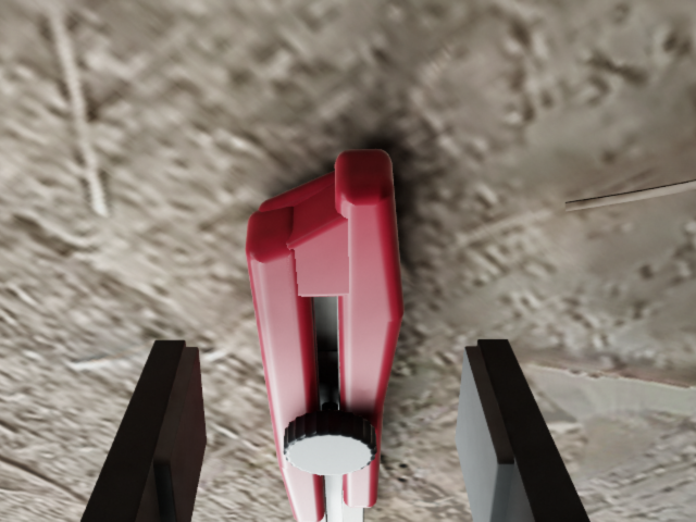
> I'd like the distance from the camera to the red utility knife at (323, 262). (Unit: cm) No need to be exact.
16 centimetres
> Depth to the spot at pixel (168, 434), please. (Unit: cm) No need to be exact.
14 centimetres
> Please give distance of the spot at pixel (190, 502) from the red utility knife at (323, 262). (Unit: cm) No need to be exact.
6 centimetres
> Quick one: depth of the spot at pixel (482, 498)? (Unit: cm) No need to be exact.
15 centimetres
> Depth to the spot at pixel (308, 385), please. (Unit: cm) No need to be exact.
19 centimetres
> distance camera the spot at pixel (314, 243)
(Unit: cm) No need to be exact.
16 centimetres
